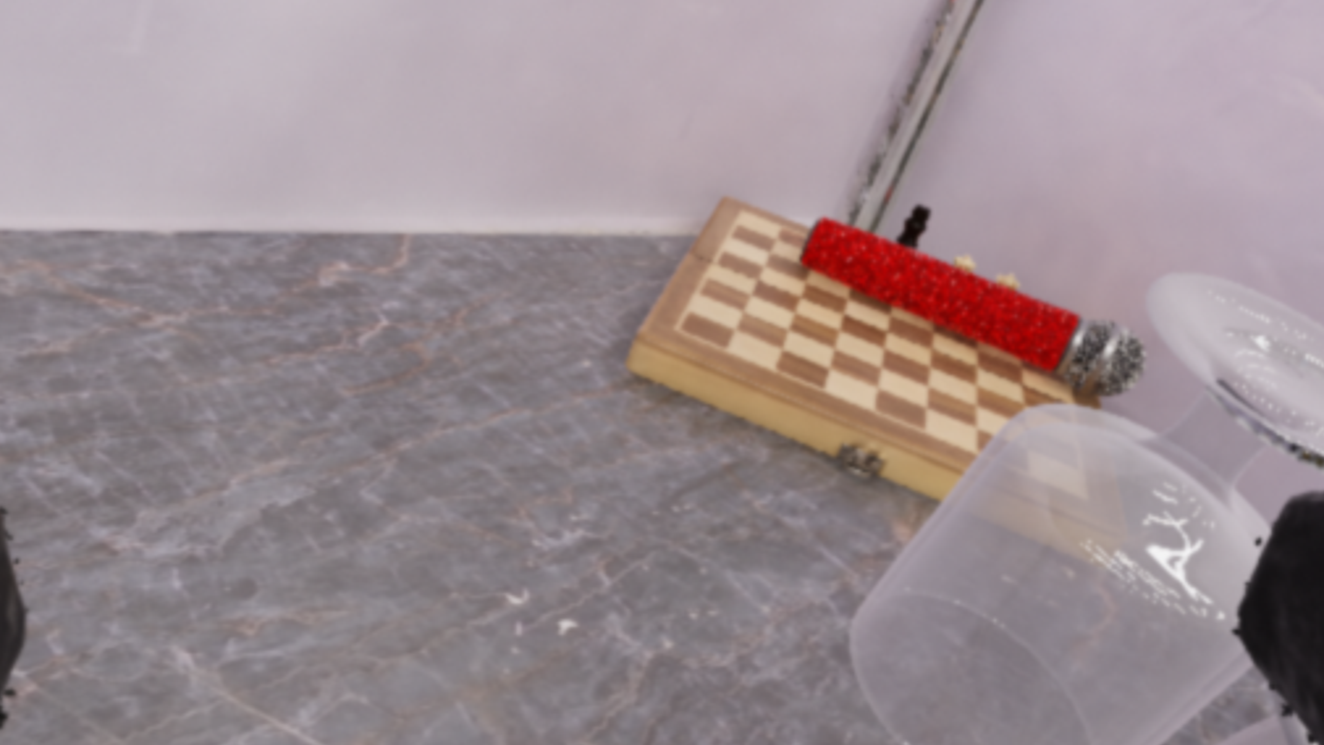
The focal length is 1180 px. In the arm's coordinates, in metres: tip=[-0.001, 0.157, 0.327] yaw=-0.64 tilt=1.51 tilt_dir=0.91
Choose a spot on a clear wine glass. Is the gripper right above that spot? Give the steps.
Clear wine glass: pixel (1107, 544)
Where the gripper would land: below the picture
Offset right in the picture ≈ 0.134 m
Offset up in the picture ≈ 0.116 m
Picture right, in the arm's axes = (cos(yaw), sin(yaw)) = (cos(-0.64), sin(-0.64)) = (0.802, -0.597)
Picture up, in the arm's axes = (-sin(yaw), cos(yaw)) = (0.597, 0.802)
Move = offset right × picture right + offset up × picture up = 0.134 × (0.802, -0.597) + 0.116 × (0.597, 0.802) = (0.177, 0.013) m
Goal = tip + move = (-0.001, 0.157) + (0.177, 0.013) = (0.176, 0.170) m
Distance to move = √(0.177² + 0.013²) = 0.177 m
Lined up (within 0.02 m)? 0.177 ≥ 0.02, so no
